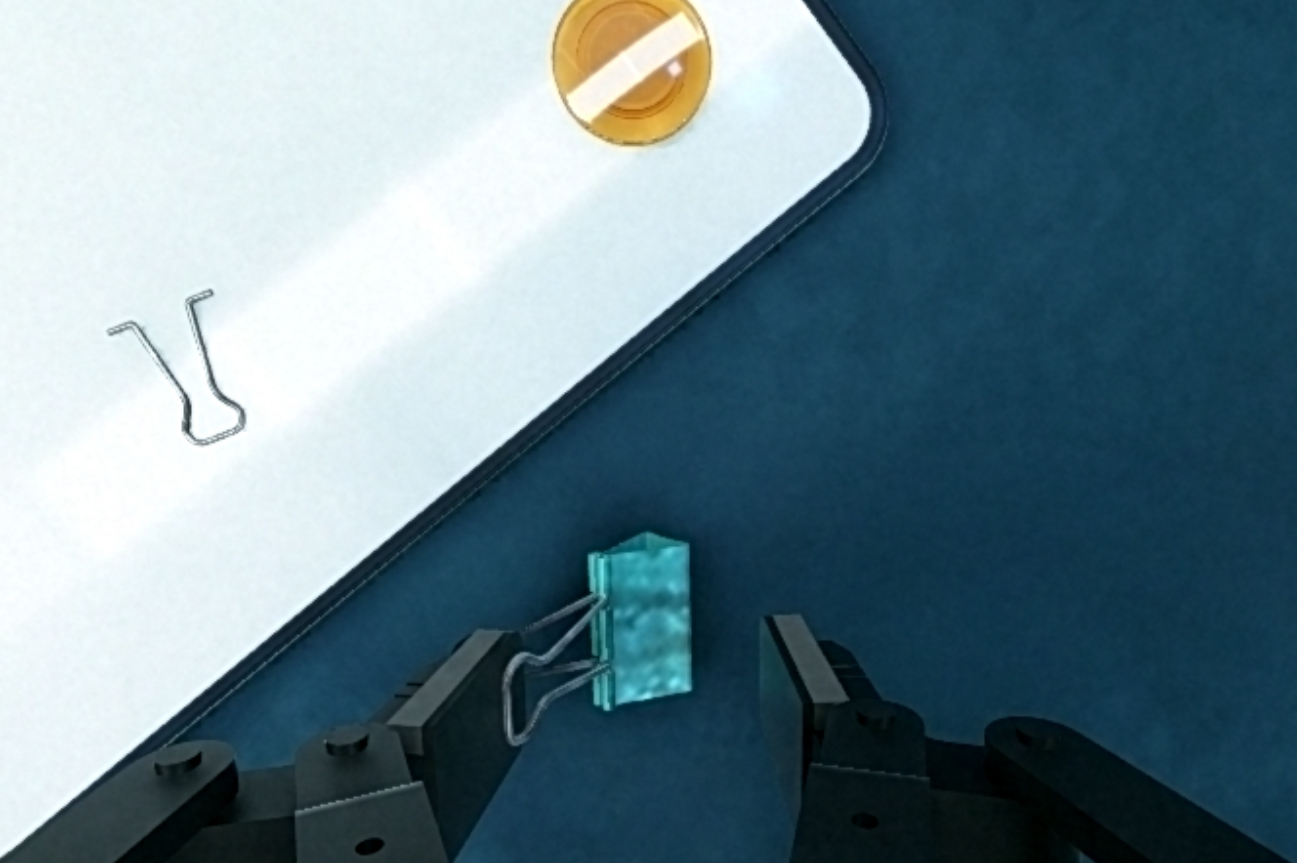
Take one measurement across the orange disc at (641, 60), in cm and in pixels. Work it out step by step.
Physical span ≈ 3.0 cm
Opposite edges: (551, 60), (712, 60)
Span in pixels = 712 − 551 = 161 px
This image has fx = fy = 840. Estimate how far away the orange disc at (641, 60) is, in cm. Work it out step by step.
Depth = focal length × physical span / span in pixels = 840 × 3.0 / 161 = 15.7 cm
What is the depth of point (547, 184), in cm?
16.6
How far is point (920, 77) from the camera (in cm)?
17.2
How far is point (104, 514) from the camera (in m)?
0.172
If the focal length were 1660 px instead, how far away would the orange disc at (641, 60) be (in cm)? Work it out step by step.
Depth = focal length × physical span / span in pixels = 1660 × 3.0 / 161 = 30.9 cm
